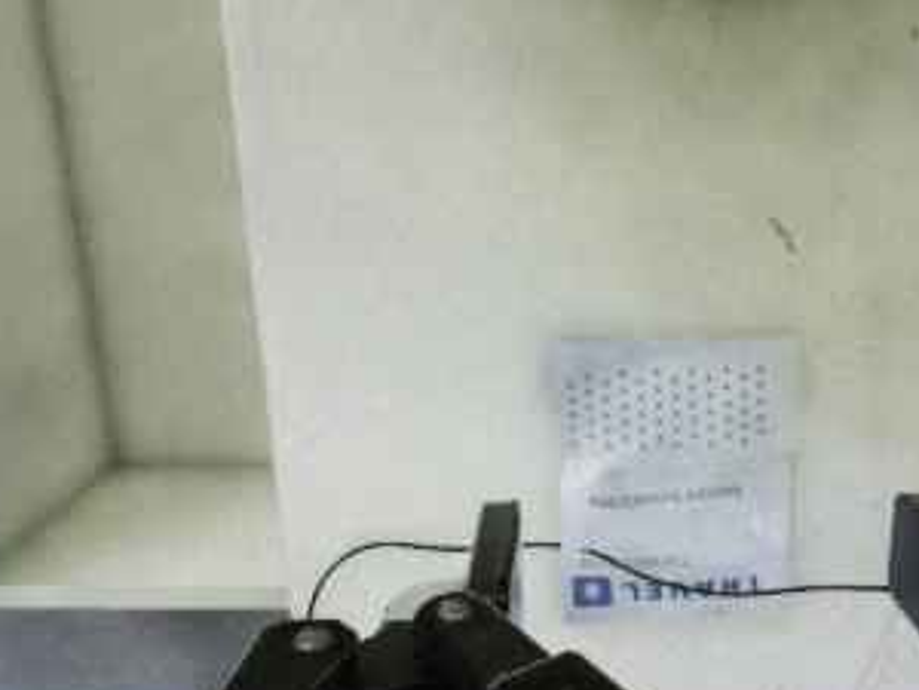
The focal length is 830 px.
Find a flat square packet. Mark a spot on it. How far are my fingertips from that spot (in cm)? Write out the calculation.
Where the fingertips would meet: at (701, 523), depth ≈ 16.9 cm
Flat square packet: at (712, 473), depth ≈ 20.6 cm
Forward = object depth - fingertip depth = 20.6 - 16.9 = 3.7 cm
Right of the fingertips ≈ 0.9 cm
Down from the fingertips ≈ -0.7 cm
Straight-line distance = sqrt(forward^2 + right^2 + down^2) = sqrt(3.7^2 + 0.9^2 + (-0.7)^2) = 3.9 cm
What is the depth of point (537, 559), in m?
0.218
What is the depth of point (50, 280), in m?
0.356
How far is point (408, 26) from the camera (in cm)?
17.9
